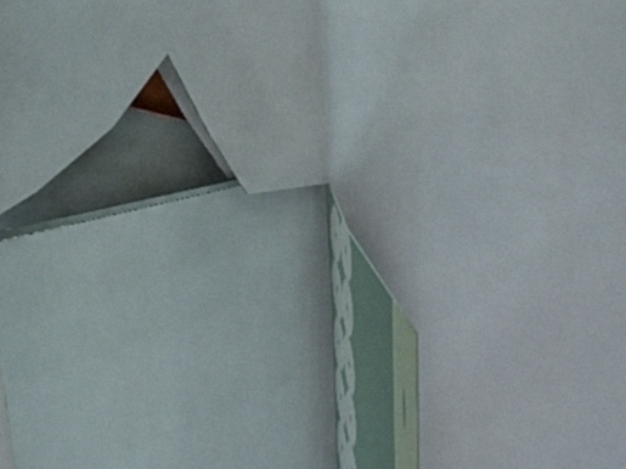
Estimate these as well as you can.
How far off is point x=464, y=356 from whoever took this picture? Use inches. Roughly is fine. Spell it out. Eight inches.
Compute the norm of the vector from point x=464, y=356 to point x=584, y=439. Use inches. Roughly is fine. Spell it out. One inch.
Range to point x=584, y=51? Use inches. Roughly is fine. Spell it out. Seven inches.
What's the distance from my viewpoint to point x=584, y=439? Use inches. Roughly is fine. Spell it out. Eight inches.
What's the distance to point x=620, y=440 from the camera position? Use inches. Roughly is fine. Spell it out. Eight inches.
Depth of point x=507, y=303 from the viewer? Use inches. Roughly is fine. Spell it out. Eight inches.
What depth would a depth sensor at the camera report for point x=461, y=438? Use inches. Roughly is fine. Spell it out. Eight inches.
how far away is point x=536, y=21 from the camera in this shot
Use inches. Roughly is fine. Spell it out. Seven inches.
